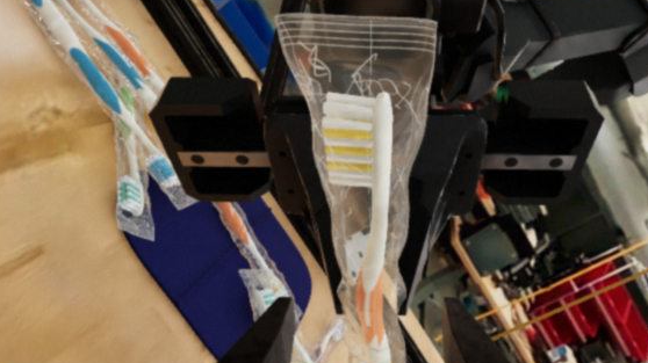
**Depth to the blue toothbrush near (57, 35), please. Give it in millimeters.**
approx. 344 mm

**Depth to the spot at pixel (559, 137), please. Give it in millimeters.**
approx. 221 mm

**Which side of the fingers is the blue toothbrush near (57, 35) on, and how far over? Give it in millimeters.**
left: 227 mm

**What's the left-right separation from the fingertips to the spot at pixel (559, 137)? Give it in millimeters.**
right: 83 mm

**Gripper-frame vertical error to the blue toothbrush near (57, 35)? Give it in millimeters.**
up: 18 mm

